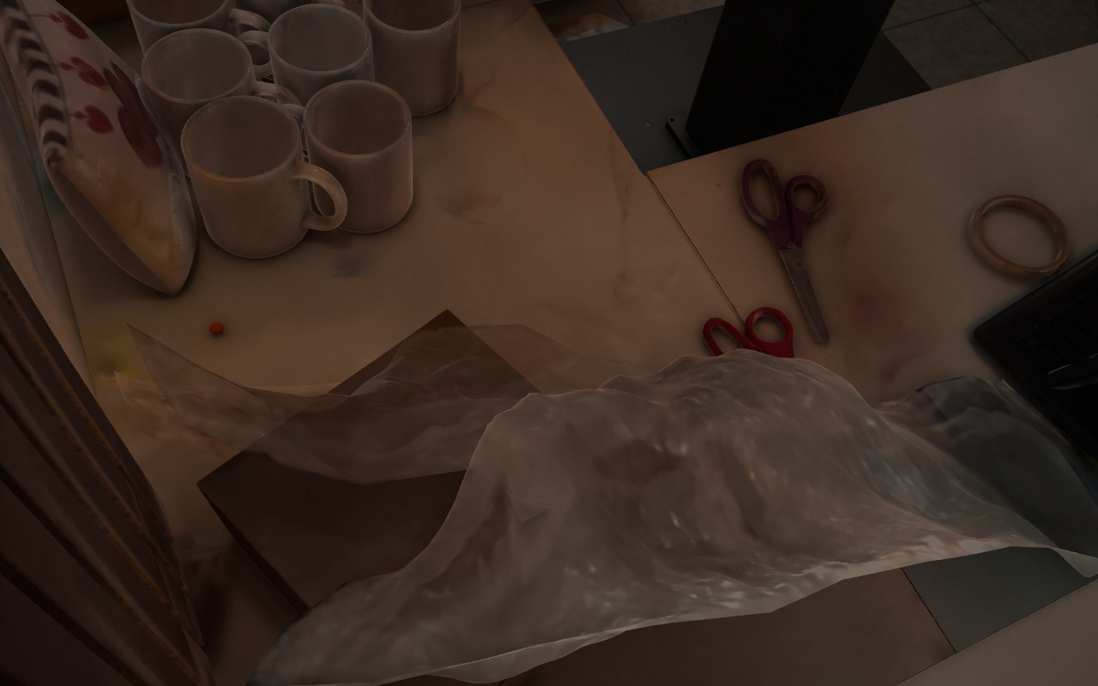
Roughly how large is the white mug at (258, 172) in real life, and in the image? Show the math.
Real span: about 12.1 cm
Endpoints: (223, 97), (292, 246)
Apparent span = sqrt((292 - 223)^2 + (246 - 97)^2) = 164 px
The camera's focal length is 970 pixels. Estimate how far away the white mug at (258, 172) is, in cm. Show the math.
Depth = focal length * real span / apparent span = 970 * 12.1 / 164 = 71.6 cm
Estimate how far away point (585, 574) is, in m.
0.473
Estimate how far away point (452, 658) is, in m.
0.443
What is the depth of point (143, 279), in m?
0.708
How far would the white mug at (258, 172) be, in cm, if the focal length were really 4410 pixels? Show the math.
Depth = focal length * real span / apparent span = 4410 * 12.1 / 164 = 325.4 cm
